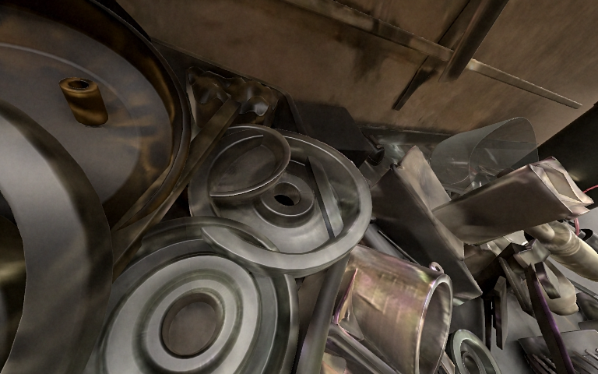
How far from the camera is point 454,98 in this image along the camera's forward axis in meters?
0.480

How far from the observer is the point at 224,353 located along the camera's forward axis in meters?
0.061

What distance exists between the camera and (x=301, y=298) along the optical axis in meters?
0.099

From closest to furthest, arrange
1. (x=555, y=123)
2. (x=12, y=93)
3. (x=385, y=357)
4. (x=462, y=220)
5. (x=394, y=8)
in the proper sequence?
(x=12, y=93)
(x=385, y=357)
(x=462, y=220)
(x=394, y=8)
(x=555, y=123)

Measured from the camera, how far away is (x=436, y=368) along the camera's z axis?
145 mm

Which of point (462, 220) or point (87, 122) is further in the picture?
point (462, 220)

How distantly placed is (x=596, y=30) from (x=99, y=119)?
97.2 cm

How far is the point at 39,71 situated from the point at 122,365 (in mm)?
107

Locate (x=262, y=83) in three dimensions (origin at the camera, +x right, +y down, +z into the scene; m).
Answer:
(-0.031, -0.088, 0.172)

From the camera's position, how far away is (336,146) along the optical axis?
240 millimetres

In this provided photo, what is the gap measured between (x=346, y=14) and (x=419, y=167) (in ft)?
0.628

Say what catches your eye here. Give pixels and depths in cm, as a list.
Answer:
- metal bracket (531, 302): 18.2 cm
- crumpled brown metal scrap (219, 99): 14.1 cm
- curved metal component (264, 171): 10.5 cm

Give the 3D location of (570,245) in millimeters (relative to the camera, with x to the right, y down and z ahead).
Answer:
(263, 56, 195)

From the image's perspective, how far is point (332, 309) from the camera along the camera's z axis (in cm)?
7.7

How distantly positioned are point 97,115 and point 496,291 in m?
0.320

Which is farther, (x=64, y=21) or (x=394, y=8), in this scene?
(x=394, y=8)

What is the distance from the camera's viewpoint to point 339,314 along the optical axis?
0.430ft

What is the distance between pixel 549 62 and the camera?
20.44 inches
